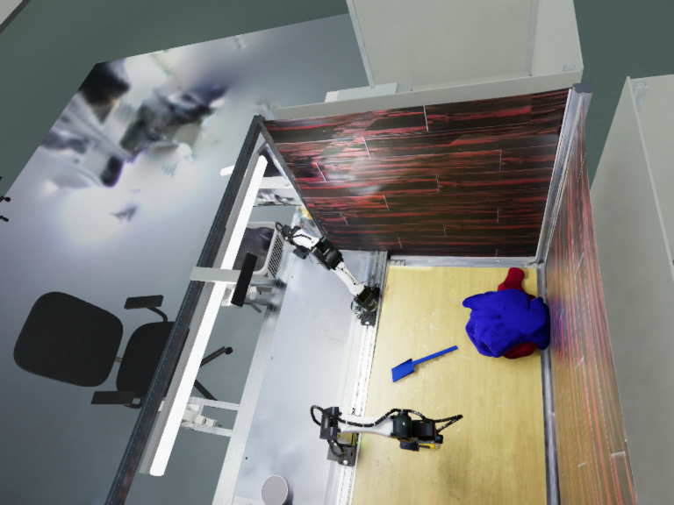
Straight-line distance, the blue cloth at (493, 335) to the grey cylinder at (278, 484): 1.1 m.
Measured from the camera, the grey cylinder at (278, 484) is 1.7 m away.
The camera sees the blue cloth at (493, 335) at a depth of 1.7 m.
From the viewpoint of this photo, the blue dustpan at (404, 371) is 1.8 m away.
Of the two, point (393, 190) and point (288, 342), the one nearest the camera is point (393, 190).
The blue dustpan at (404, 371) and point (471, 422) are 0.3 m apart.
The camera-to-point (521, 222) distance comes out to 1.8 m.
